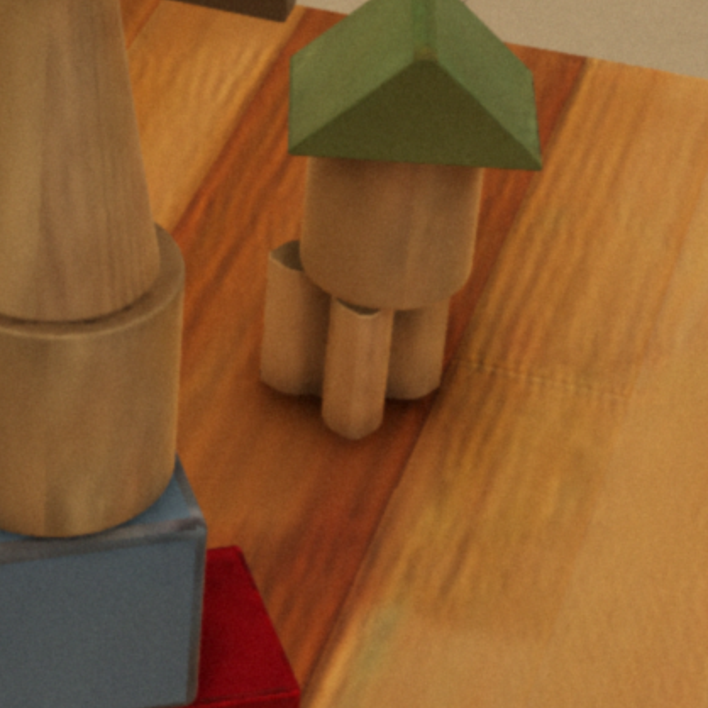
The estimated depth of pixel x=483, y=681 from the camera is 46.6 centimeters.
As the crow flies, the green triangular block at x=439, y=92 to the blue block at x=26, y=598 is 14.6 centimeters.
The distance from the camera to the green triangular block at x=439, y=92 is 47.1 centimeters.
